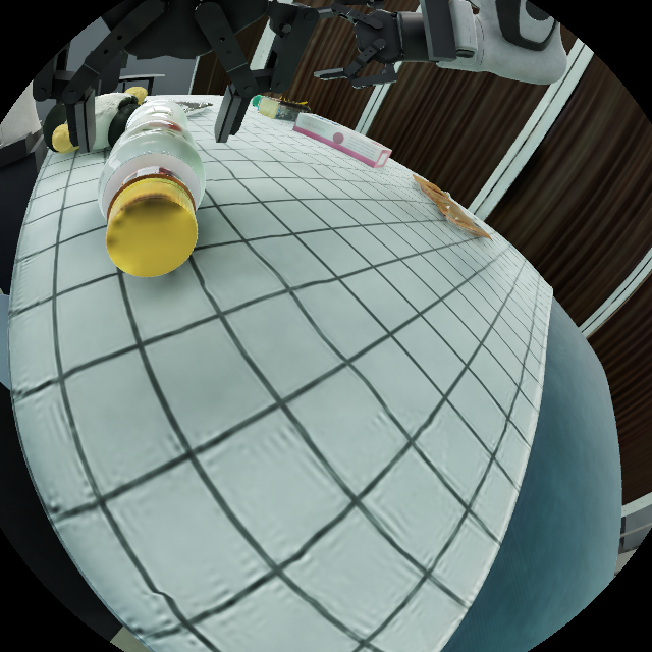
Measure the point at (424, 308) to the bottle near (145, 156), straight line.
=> 181 mm
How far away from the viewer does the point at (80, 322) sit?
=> 76 mm
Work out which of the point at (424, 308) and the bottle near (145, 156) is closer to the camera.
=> The bottle near (145, 156)
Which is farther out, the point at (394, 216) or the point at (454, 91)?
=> The point at (454, 91)
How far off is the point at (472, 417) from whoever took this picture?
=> 125 mm
